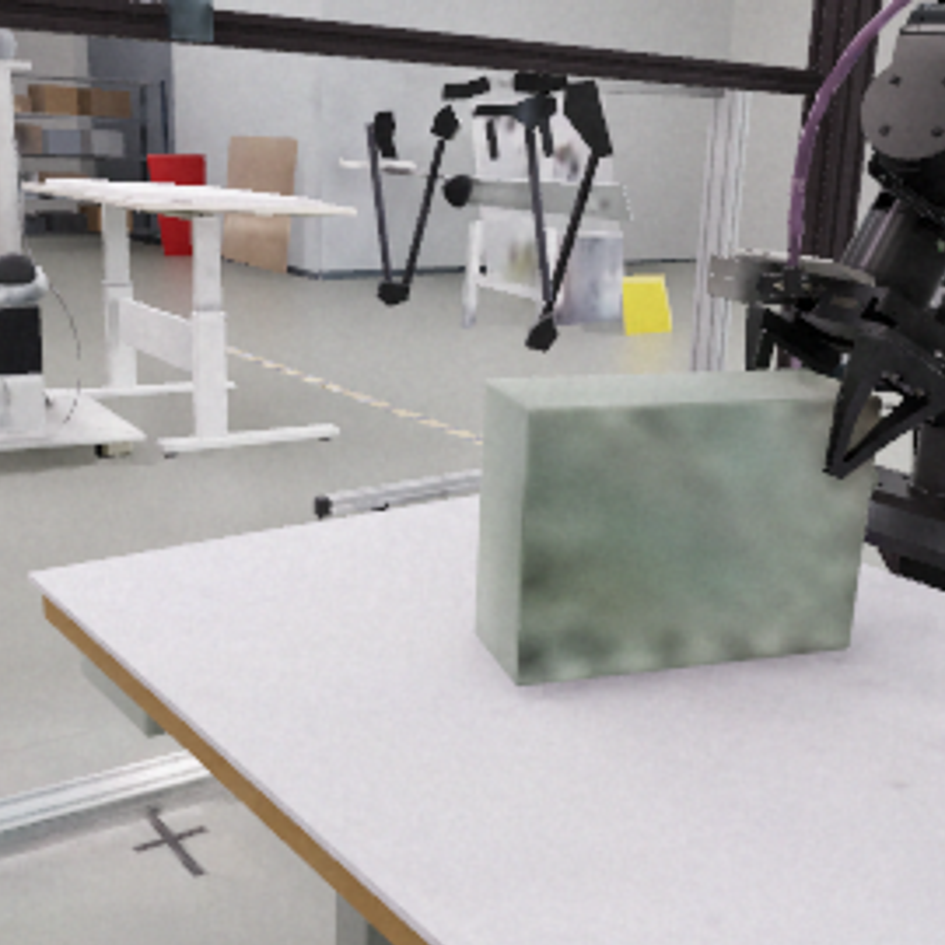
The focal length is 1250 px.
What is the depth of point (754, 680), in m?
0.70
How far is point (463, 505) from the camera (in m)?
1.00
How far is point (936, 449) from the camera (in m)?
0.93
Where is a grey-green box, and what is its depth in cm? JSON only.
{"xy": [631, 582], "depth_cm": 67.6}
